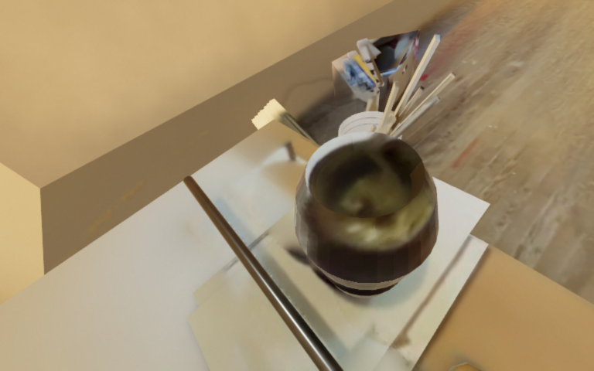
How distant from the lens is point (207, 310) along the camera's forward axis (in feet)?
0.707

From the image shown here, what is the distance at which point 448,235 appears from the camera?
21.5cm

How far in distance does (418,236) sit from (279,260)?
149 mm

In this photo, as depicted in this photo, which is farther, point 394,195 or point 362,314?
point 362,314

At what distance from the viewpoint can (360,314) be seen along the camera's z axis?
0.190m

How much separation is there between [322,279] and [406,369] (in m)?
0.082

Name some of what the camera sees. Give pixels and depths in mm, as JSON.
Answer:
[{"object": "dark brown rounded vessel", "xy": [363, 273], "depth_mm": 120}]

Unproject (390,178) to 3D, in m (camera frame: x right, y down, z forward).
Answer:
(0.048, -0.004, 0.125)

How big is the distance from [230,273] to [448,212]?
213mm

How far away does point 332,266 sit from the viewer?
12.5 centimetres

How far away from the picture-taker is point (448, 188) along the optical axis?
24.4 centimetres

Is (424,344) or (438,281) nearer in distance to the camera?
(424,344)

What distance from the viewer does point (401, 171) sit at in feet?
0.416

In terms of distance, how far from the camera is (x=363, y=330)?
183 mm

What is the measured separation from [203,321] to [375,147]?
0.200 m

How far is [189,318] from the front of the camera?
21.4 centimetres

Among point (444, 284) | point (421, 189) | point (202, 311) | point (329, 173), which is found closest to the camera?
point (421, 189)

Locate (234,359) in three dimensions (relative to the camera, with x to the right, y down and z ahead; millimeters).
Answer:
(-48, 133, 188)
